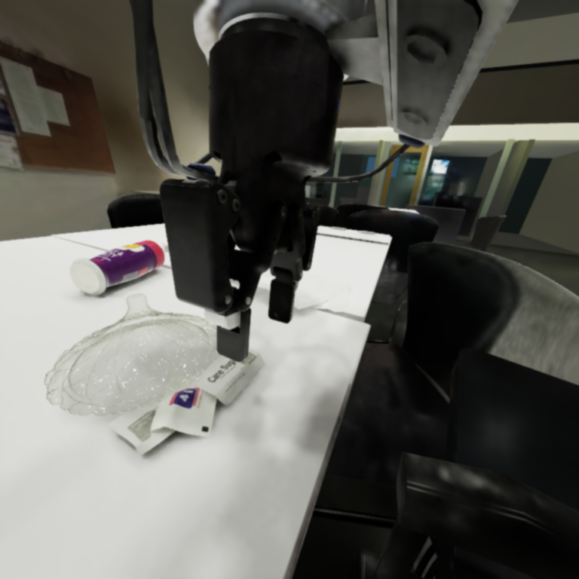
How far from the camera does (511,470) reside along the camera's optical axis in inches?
5.33

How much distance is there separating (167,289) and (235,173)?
27.1 centimetres

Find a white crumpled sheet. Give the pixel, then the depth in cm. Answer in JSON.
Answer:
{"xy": [326, 290], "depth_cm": 37.1}

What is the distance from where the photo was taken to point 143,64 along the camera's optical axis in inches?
2.67

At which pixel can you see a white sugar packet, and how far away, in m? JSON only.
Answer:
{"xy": [200, 408], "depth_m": 0.158}

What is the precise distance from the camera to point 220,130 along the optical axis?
120mm

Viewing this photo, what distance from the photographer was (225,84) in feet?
0.368

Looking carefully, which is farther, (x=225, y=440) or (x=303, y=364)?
(x=303, y=364)

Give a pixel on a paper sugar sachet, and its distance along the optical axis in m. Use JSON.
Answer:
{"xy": [231, 377], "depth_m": 0.179}

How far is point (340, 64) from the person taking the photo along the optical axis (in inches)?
4.94

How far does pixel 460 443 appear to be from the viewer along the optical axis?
0.488ft

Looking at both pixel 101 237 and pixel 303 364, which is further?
pixel 101 237

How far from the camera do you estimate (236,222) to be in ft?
0.449

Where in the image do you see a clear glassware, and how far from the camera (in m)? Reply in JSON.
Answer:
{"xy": [139, 369], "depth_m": 0.168}

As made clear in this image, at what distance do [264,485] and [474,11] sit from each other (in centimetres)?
19.9

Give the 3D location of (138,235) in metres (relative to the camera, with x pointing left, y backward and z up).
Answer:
(0.409, -0.642, 0.146)

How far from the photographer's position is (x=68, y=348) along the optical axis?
213 millimetres

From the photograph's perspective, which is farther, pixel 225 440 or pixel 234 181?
pixel 225 440

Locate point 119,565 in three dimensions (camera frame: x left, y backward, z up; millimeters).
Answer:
(69, -97, -112)

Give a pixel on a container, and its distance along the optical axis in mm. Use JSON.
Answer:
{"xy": [93, 271], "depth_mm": 289}

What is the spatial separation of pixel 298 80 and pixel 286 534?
0.681 feet

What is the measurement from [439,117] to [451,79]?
3.7 centimetres
